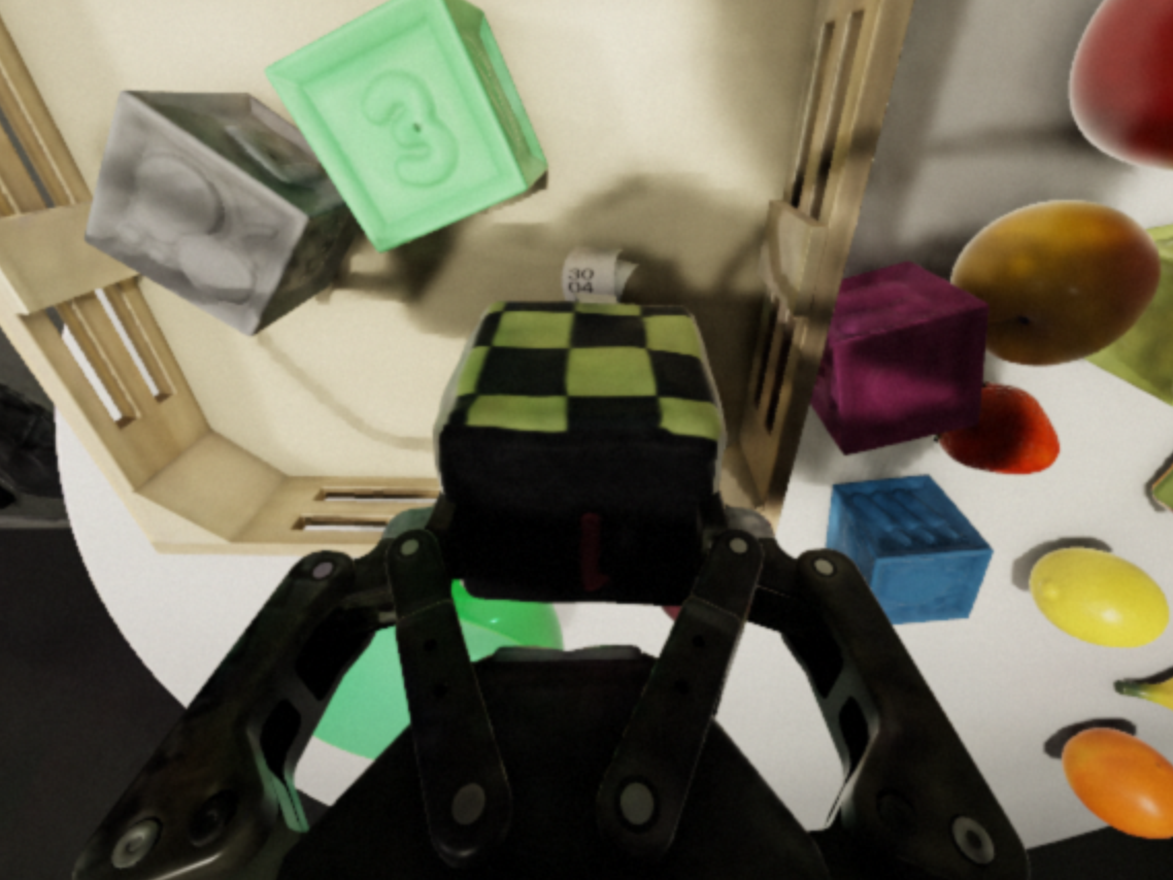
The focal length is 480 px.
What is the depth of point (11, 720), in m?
0.908
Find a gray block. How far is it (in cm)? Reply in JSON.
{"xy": [273, 221], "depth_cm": 15.3}
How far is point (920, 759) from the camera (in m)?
0.080
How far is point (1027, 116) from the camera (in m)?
0.183
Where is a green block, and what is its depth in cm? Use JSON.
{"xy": [413, 60], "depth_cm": 13.3}
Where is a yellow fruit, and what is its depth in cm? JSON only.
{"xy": [1081, 277], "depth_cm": 15.8}
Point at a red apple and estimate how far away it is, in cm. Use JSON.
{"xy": [1155, 85], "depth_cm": 14.1}
